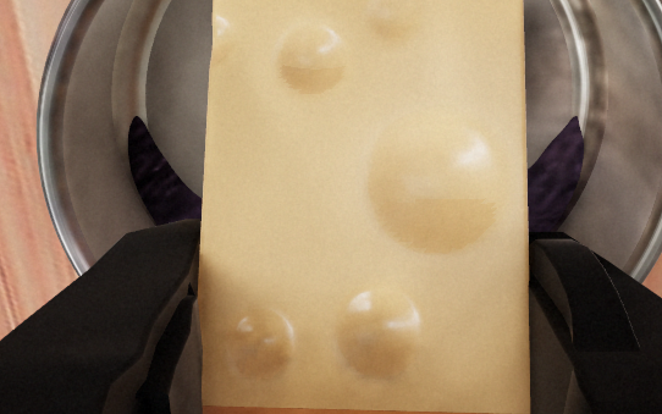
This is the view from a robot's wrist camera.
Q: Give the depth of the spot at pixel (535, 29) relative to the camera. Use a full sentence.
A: The camera sees the spot at pixel (535, 29) at a depth of 12.1 cm.
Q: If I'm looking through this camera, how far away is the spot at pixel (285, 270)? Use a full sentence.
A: The spot at pixel (285, 270) appears at a camera distance of 7.8 cm.
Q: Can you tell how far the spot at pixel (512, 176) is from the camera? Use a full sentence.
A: Along the camera's viewing axis, the spot at pixel (512, 176) is 8.0 cm out.
